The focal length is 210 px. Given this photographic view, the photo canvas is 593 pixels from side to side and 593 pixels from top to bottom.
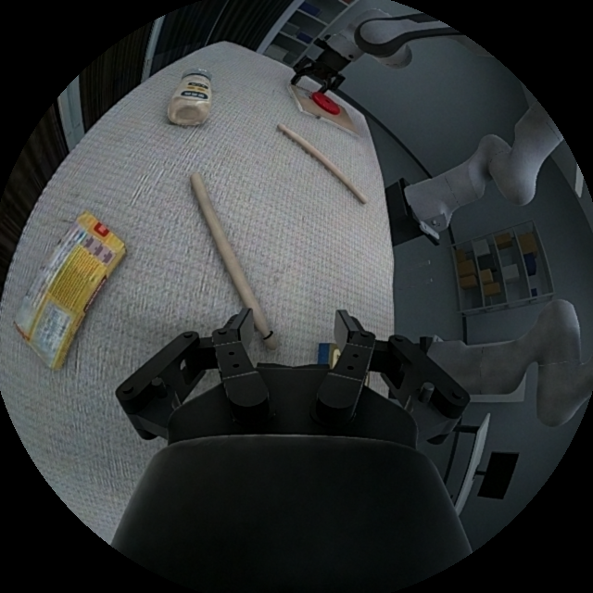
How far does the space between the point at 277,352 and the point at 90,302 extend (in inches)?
8.50

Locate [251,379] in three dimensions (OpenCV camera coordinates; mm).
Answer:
(-14, 26, 64)

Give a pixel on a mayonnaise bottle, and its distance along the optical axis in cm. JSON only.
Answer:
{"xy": [187, 102], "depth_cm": 18.2}

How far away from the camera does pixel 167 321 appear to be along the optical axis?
18.8 cm

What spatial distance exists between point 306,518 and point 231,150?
0.360 meters

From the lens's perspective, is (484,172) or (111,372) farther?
(484,172)

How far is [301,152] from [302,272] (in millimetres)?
245

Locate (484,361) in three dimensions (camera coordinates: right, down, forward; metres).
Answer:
(0.381, 0.133, 0.303)

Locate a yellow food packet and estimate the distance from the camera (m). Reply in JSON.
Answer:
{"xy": [93, 259], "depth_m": 0.135}

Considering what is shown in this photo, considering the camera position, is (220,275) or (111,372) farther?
(220,275)

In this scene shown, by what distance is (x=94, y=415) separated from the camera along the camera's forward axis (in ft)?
0.397

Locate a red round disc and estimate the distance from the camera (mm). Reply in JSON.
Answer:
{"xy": [322, 102], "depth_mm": 395}

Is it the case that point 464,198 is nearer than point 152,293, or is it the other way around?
point 152,293

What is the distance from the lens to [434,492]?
18 millimetres

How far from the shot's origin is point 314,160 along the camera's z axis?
35.5cm

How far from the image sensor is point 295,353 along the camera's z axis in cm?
26.1

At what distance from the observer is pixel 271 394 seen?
0.225ft

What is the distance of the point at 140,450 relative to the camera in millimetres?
139

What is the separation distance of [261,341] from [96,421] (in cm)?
21.3

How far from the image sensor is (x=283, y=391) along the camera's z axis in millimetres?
70

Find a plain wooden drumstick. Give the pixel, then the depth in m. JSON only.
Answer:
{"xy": [353, 187], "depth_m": 0.379}
